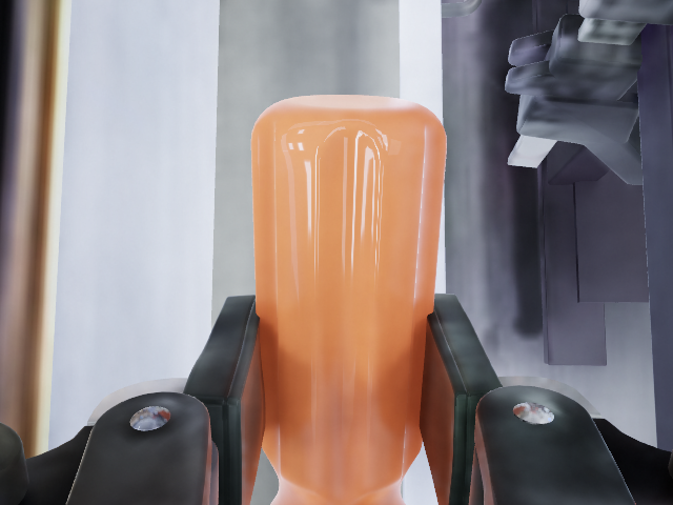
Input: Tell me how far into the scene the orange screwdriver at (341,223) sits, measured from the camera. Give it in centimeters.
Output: I'd say 8.3 cm.
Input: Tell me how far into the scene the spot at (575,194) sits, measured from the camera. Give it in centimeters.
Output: I'd say 78.1 cm.
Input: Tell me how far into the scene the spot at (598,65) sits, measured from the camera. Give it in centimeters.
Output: I'd say 22.6 cm.
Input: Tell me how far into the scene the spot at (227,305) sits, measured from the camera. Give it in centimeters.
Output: I'd say 10.2 cm.
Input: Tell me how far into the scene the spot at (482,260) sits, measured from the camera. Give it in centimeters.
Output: I'd say 90.8 cm.
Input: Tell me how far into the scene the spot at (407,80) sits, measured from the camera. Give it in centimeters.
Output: I'd say 26.6 cm.
